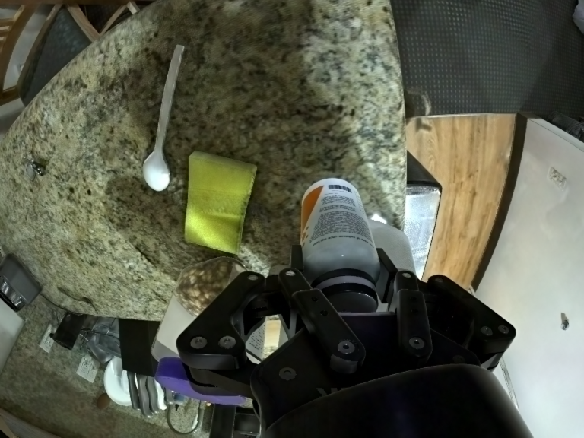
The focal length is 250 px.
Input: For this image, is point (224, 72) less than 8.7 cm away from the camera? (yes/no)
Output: no
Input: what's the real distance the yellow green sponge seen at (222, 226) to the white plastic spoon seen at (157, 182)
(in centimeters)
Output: 9.1
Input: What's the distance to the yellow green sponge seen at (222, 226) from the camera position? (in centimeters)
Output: 27.6
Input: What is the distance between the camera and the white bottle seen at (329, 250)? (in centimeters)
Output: 13.6
